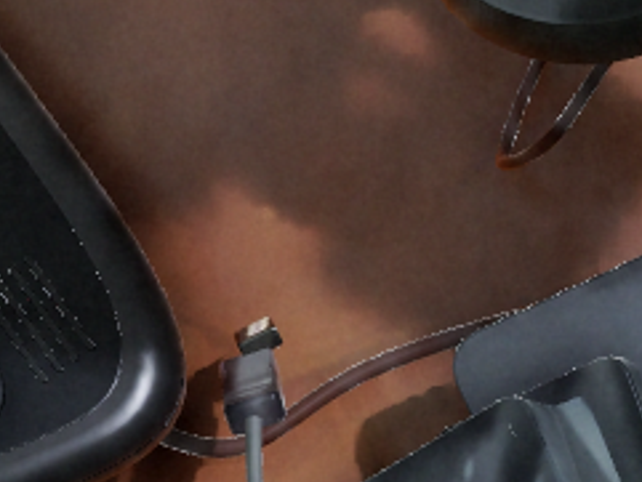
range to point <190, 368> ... 62 cm
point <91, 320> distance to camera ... 58 cm
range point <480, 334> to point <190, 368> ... 8 cm
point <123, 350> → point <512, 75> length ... 11 cm
